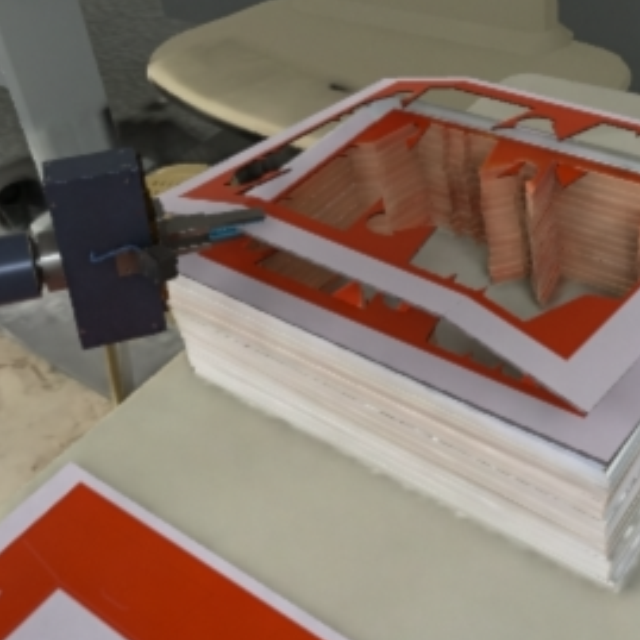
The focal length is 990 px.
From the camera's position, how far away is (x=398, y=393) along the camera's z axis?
2.711 ft

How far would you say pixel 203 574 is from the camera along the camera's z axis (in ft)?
2.88

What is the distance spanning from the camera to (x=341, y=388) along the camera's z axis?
889mm

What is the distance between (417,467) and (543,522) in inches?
5.07

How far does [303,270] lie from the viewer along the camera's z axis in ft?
3.62

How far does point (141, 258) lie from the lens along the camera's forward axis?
2.636 feet

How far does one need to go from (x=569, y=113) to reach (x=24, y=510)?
0.66 metres

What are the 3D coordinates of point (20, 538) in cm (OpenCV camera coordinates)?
(-27.4, 19.8, 93.8)

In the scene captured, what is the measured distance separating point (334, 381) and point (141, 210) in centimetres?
23.1

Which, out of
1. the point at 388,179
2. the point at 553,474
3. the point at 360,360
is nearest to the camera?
the point at 553,474

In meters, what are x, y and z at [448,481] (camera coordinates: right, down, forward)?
(0.111, 0.137, 0.870)

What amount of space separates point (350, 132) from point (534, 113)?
0.744 ft

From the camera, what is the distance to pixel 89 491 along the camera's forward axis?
3.177ft

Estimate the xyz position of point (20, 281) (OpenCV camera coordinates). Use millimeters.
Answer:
(-237, -32, 789)

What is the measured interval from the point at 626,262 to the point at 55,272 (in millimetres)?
585

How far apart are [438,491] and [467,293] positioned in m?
0.23

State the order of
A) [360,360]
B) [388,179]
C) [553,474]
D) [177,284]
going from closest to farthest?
[553,474]
[360,360]
[177,284]
[388,179]

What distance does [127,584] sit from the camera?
0.88m

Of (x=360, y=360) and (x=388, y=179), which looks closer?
(x=360, y=360)

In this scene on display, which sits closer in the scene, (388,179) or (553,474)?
(553,474)

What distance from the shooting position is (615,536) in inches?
30.79

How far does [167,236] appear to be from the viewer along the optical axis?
81.2cm
